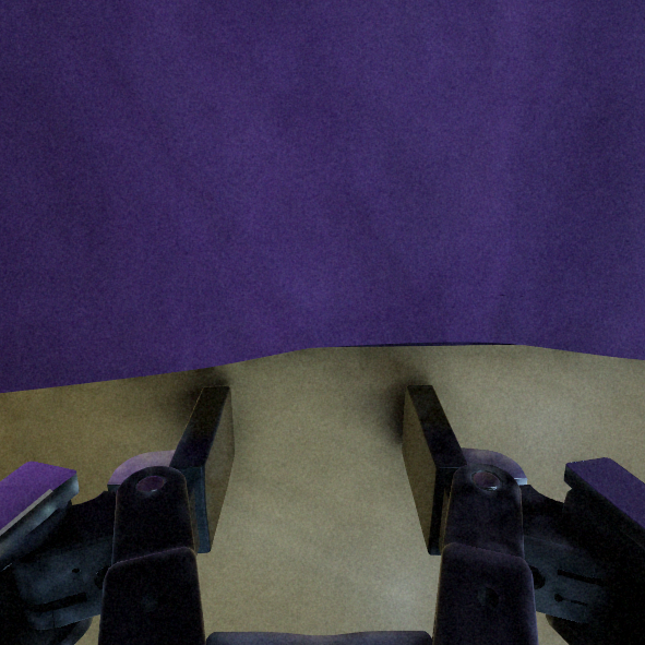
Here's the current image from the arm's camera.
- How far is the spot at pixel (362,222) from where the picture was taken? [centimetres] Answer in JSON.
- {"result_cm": 11.4}
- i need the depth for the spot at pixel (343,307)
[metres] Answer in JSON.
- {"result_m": 0.119}
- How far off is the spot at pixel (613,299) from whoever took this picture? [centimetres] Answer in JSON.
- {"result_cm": 11.2}
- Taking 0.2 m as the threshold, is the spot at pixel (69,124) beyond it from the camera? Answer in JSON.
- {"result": false}
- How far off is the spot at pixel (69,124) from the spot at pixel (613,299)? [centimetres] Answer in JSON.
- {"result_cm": 11.6}
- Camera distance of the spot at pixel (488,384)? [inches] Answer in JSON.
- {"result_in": 5.4}
